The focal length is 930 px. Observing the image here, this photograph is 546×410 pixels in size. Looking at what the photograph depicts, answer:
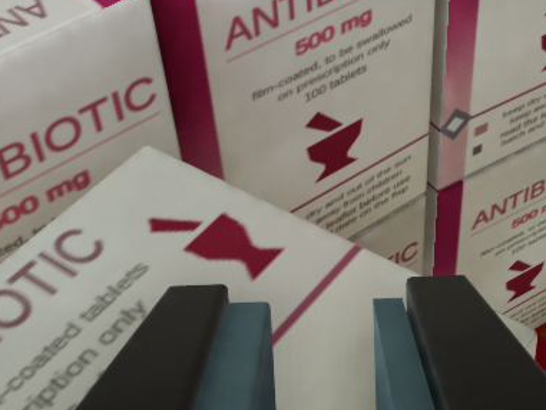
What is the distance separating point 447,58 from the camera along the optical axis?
0.720 feet

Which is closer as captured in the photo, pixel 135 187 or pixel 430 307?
pixel 430 307

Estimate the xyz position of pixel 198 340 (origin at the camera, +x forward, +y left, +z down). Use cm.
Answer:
(5.4, 0.4, 0.8)

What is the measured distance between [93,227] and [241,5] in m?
0.075

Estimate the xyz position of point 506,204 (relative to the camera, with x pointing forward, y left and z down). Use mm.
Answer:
(271, -68, 0)

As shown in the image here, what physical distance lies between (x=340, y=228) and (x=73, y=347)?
5.46 inches

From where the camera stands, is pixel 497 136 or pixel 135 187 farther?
pixel 497 136

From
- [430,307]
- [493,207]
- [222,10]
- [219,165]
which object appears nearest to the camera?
[430,307]

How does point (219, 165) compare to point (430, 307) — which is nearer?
point (430, 307)

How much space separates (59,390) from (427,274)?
191 mm

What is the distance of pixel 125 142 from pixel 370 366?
8.8 centimetres

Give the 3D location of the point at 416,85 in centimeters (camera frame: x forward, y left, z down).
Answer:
(22.1, -3.4, -2.8)

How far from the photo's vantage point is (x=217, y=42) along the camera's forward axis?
0.579 feet

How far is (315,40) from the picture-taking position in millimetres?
192

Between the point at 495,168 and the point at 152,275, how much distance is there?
0.168 m

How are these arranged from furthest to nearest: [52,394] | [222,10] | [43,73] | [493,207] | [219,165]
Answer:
[493,207] → [219,165] → [222,10] → [43,73] → [52,394]

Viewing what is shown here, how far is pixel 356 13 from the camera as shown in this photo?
195 millimetres

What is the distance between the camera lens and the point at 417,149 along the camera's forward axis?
0.236m

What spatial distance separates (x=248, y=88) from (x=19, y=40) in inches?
2.12

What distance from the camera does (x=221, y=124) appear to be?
0.189 meters

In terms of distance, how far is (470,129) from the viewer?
240 millimetres

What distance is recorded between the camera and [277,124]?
19.9 centimetres

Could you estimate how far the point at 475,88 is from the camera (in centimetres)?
23.1
